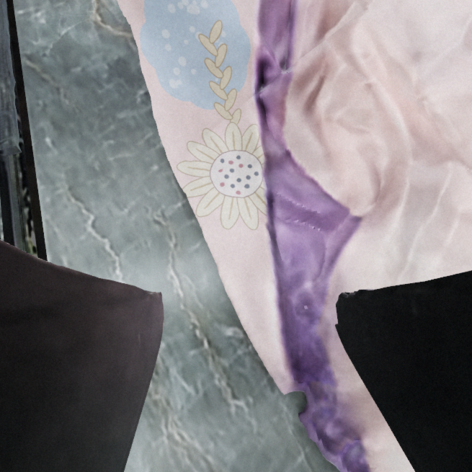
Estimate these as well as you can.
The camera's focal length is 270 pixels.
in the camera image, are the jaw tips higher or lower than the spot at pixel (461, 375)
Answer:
In the camera image, the jaw tips appear higher than the spot at pixel (461, 375).
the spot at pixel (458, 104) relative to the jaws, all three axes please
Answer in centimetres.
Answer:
Go 13.8 cm right, 5.2 cm up and 11.7 cm forward.
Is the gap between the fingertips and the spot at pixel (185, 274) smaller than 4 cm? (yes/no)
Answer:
No
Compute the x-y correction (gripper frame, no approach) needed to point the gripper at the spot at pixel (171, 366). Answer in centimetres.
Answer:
Aligning the claw with the spot at pixel (171, 366) in the gripper frame takes 3.3 cm left and 6.1 cm down.
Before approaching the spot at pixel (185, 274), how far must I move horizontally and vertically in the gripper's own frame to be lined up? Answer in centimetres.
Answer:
Aligning the claw with the spot at pixel (185, 274) in the tool frame takes 2.8 cm left and 2.9 cm down.
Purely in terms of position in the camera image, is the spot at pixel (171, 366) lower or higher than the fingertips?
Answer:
In the camera image, the spot at pixel (171, 366) appears lower than the fingertips.
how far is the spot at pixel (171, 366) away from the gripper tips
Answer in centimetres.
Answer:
approx 7.2 cm
